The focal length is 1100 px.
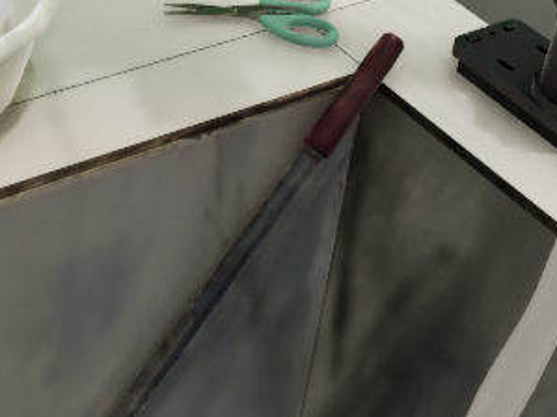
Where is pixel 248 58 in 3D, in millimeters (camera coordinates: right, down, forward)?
(-20, -105, 791)

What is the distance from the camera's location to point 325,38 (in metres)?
0.81

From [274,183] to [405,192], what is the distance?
9.4 cm

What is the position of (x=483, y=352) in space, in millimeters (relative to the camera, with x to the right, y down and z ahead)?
(145, 102, 772)

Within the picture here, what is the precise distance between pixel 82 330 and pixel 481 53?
0.34 m

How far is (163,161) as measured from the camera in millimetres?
722

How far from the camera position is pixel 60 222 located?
69.7 cm

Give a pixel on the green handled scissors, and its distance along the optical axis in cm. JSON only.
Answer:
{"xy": [325, 41], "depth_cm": 80.6}

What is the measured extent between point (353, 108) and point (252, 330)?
0.681 feet

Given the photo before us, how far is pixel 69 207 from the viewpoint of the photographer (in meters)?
0.69

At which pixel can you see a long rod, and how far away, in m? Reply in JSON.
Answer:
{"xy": [261, 222], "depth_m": 0.787}

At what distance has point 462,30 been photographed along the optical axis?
853mm

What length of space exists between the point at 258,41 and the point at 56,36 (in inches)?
5.50

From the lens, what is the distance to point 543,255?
70.5cm

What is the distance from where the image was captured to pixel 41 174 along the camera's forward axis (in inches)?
26.45

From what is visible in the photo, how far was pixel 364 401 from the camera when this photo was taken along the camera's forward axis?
90.2 centimetres
